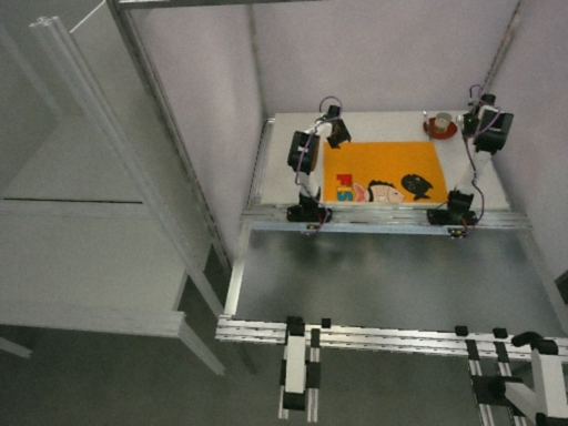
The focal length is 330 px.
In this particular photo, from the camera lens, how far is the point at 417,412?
162.9 centimetres

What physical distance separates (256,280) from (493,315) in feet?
2.81

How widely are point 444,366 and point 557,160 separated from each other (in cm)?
115.4

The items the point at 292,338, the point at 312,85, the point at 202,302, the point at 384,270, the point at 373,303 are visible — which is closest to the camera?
the point at 292,338

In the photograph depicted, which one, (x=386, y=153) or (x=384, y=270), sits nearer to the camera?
(x=384, y=270)

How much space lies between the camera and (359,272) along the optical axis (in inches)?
50.57

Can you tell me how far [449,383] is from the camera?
1696 millimetres

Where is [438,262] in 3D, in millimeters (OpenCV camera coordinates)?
(608, 194, 1286)

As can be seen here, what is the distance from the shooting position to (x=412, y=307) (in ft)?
3.88

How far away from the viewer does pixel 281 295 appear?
4.094 ft

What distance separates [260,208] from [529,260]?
1.11 metres

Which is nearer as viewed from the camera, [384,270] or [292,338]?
[292,338]

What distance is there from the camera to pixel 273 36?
1647 mm

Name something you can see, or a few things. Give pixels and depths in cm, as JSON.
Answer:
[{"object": "orange-red plate", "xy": [452, 127], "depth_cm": 177.7}, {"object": "orange cloth", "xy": [395, 174], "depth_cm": 159.5}]

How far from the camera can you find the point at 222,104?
3.887 feet

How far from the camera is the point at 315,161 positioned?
1.16m

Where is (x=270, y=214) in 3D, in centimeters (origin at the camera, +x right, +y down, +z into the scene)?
(-6.4, 0.8, 150.3)

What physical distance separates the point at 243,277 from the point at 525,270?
1078mm
